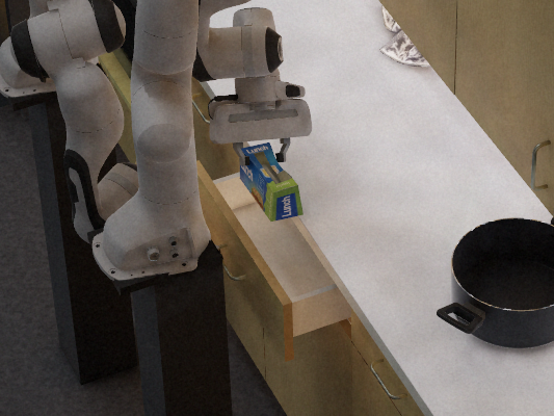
How far off is the black pot at x=530, y=275 from whoever took this picture? Roughly is fine.
About 4.4 meters.

Camera-to-blue box at x=270, y=176 range? Roughly is fine.
About 4.5 meters.

I'd like to know the distance between the spot at pixel x=512, y=89 and the black pot at x=530, y=275. Roughly is fine.
About 0.5 meters.

